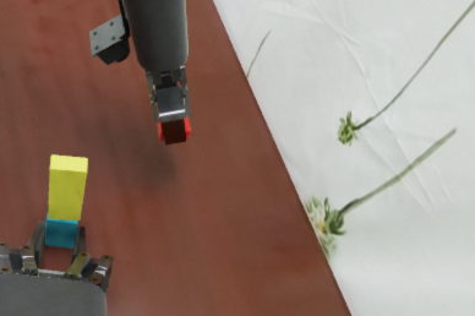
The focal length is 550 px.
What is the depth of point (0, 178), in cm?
57.2
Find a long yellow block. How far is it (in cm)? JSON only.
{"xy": [74, 176], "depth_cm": 43.4}
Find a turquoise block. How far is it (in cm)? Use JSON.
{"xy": [67, 229], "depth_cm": 51.3}
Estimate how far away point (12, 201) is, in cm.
56.2
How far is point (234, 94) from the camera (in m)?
0.71
